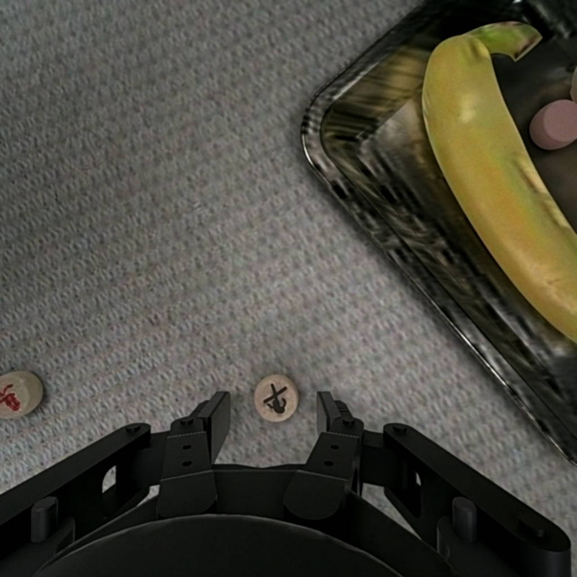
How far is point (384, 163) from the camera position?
0.565ft

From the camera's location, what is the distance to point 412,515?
93mm

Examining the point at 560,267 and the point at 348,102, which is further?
the point at 348,102

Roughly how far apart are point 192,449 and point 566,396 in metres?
0.208

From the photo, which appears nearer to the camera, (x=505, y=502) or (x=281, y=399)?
(x=505, y=502)

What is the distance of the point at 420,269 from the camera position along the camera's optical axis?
0.153m

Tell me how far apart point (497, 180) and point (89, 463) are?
0.649ft

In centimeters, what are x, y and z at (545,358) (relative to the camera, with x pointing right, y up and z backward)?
(15.0, -4.1, -17.0)

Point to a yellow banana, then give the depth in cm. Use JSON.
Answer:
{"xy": [500, 197], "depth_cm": 14.1}

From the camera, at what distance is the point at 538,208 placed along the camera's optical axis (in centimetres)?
13.6

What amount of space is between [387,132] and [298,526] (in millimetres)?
191

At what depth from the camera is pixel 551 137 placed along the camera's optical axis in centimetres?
16.1

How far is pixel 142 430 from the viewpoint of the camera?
0.357 ft

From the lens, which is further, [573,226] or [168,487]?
[573,226]

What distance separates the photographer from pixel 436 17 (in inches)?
6.13

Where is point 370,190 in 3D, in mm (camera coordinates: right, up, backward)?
(46, 55, -164)

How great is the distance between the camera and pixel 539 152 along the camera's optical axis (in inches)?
6.76

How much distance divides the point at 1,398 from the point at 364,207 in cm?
22.4
